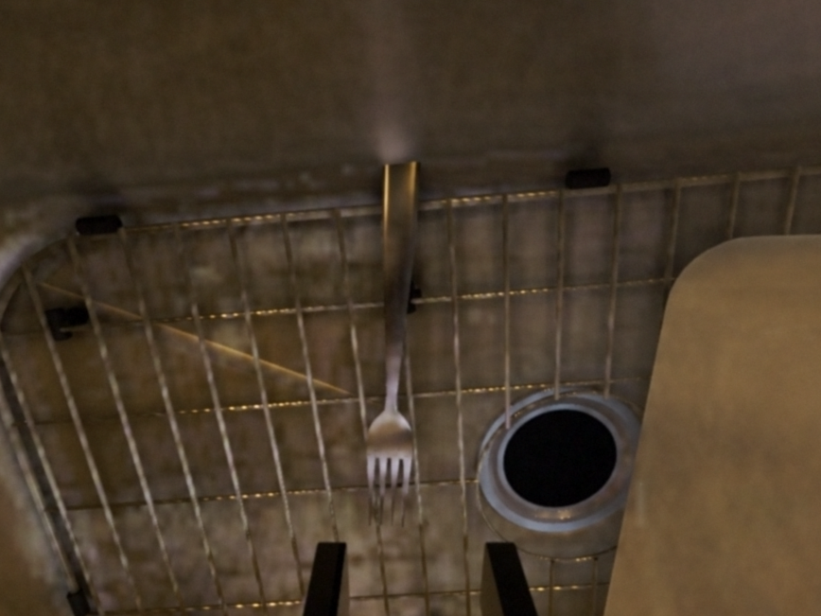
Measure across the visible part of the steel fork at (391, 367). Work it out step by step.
Real span ≈ 19.5 cm
Endpoints: (389, 521), (394, 163)
Span in pixels = √((394 - 389)² + (521 - 163)²) = 358 px
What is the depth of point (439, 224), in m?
0.240
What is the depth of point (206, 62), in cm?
8.1
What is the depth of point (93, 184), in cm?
20.5
